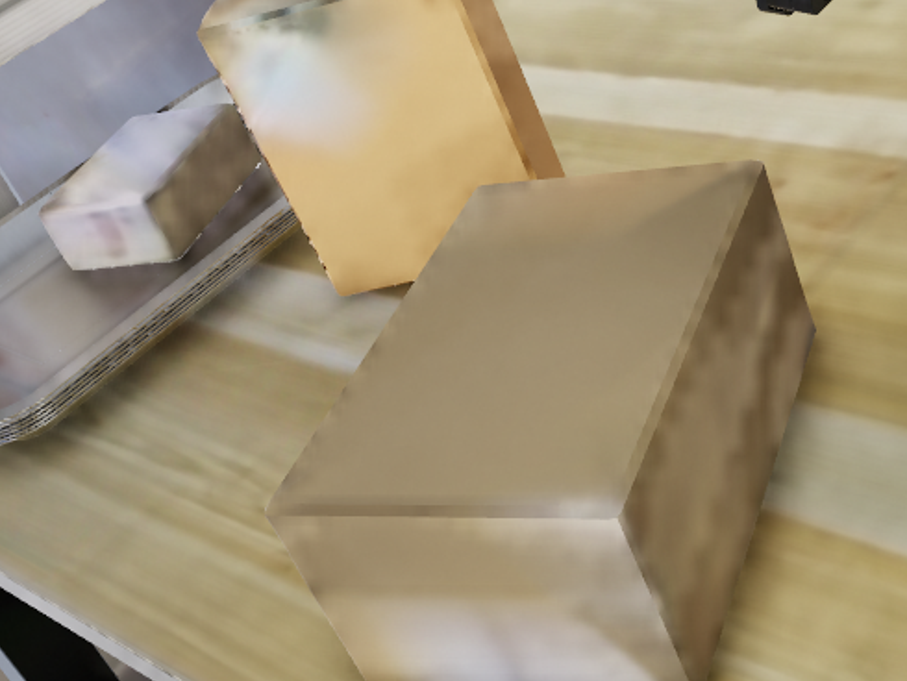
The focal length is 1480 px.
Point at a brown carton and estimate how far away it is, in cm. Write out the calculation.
Pixel: (595, 326)
Edges: (364, 359), (767, 485)
Size in pixels = √((767 - 364)² + (485 - 359)²) = 422 px
Real size ≈ 14.7 cm
Depth = focal length × real size / size in pixels = 1480 × 14.7 / 422 = 51.6 cm
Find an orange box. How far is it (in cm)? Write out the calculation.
Pixel: (380, 91)
Edges: (264, 158), (516, 53)
Size in pixels = √((516 - 264)² + (158 - 53)²) = 273 px
Real size ≈ 12.6 cm
Depth = focal length × real size / size in pixels = 1480 × 12.6 / 273 = 68.3 cm
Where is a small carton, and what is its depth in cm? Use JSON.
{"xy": [143, 195], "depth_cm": 76.6}
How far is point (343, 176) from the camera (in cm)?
68.7
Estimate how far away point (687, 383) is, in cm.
46.8
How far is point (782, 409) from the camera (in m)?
0.55
